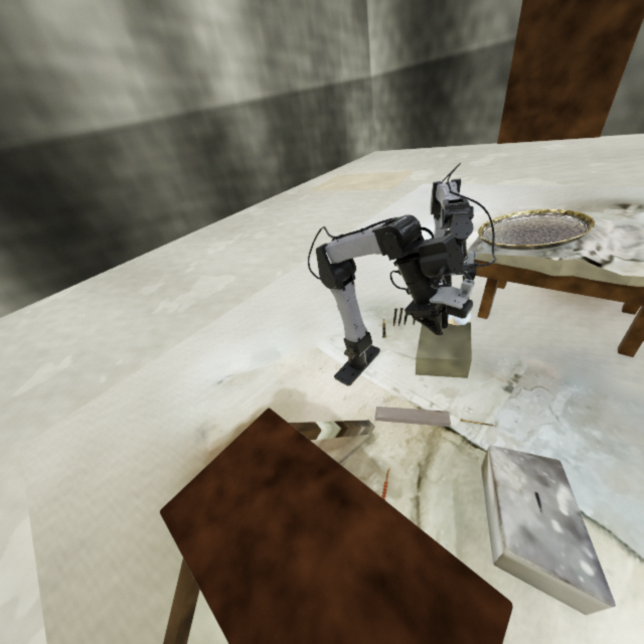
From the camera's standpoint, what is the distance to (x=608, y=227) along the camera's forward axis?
2.867 ft

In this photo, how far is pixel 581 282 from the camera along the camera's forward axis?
808 millimetres

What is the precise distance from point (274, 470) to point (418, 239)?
543 mm

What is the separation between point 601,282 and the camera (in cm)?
77.9

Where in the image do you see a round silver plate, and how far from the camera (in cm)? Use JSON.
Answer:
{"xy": [526, 231], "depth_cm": 95.6}

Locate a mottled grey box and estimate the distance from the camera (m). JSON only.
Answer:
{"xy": [543, 546], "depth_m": 0.484}

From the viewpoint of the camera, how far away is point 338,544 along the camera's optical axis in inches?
16.14

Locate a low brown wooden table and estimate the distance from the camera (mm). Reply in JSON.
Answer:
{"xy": [634, 334], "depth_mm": 817}

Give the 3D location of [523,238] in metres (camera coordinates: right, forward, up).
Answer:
(0.665, 0.921, 0.274)

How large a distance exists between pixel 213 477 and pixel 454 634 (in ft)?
1.356

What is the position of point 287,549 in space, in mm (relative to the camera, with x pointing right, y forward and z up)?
(-52, 416, -340)

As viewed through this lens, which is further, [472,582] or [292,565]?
[292,565]

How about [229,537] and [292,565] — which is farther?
[229,537]

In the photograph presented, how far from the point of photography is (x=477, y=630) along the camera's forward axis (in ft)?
1.066

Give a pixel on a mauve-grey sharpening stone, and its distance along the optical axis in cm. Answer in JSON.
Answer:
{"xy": [397, 418], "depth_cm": 81.2}

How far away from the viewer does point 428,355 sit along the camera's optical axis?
88.7 centimetres

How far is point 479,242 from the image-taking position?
0.999 m

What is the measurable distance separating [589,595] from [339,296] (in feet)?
2.381

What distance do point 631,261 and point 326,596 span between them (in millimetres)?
1055

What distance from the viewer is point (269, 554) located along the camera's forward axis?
0.416 m

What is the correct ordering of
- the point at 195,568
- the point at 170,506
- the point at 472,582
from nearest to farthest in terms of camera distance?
the point at 472,582, the point at 195,568, the point at 170,506
